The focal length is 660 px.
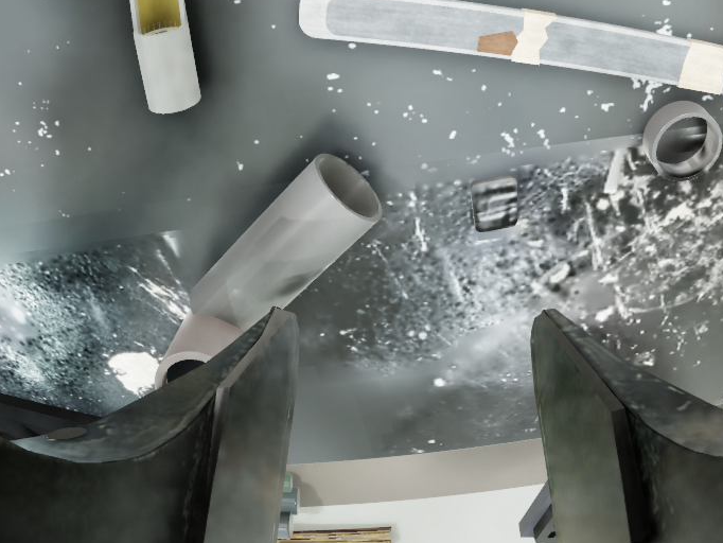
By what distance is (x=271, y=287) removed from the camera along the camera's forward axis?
0.27 metres

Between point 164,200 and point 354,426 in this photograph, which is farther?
point 354,426

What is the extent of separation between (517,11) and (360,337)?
0.18m

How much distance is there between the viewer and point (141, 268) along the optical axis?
0.31 metres

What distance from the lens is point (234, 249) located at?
0.27 metres

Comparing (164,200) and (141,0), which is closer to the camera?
(141,0)

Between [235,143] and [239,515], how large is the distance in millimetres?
192

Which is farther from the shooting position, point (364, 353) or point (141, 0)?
point (364, 353)

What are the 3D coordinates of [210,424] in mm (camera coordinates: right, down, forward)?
(-23, 23, 95)

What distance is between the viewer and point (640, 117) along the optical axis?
0.25 m

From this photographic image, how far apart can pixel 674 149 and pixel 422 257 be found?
12.4 cm

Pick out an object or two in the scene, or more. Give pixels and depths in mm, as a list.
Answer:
- gray pipe ring (666,111): 243 mm
- short hollow cylinder (155,46): 218 mm
- long flat gray bar (595,44): 227 mm

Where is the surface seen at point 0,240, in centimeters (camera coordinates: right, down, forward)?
(-18.5, -1.2, 30.3)

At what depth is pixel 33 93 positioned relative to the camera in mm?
253

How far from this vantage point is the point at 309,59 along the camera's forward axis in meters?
0.24

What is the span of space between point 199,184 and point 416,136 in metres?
0.10

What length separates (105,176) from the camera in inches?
10.94

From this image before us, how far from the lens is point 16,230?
0.981 ft
